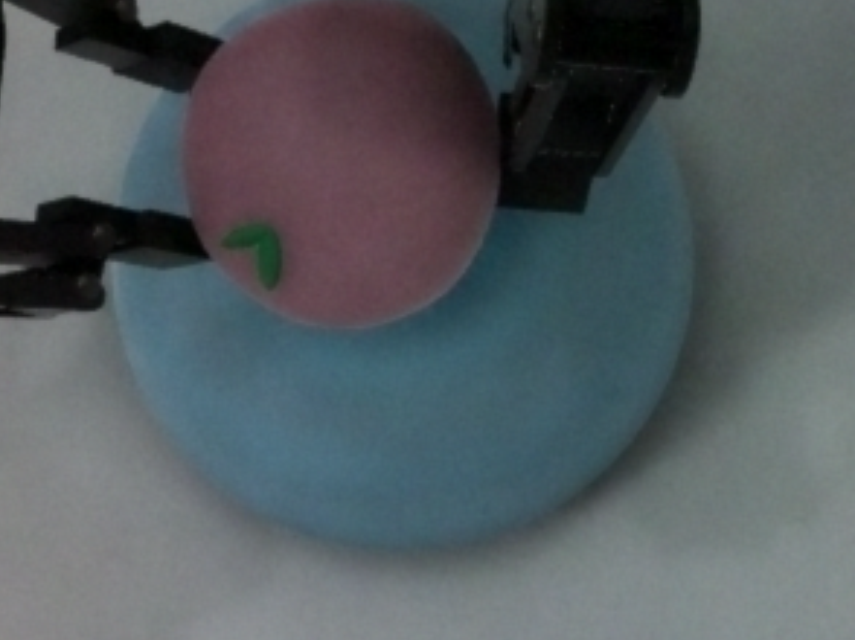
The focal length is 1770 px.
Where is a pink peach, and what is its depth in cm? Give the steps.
Pixel: (353, 161)
Edges: (180, 160), (497, 160)
Span in the image = 497 - 180 = 317 px
True span ≈ 6.0 cm
Distance = focal length × true span / span in the image = 1770 × 6.0 / 317 = 33.5 cm
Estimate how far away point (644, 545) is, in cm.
44.4
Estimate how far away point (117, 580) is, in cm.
44.3
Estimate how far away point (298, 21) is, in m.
0.330
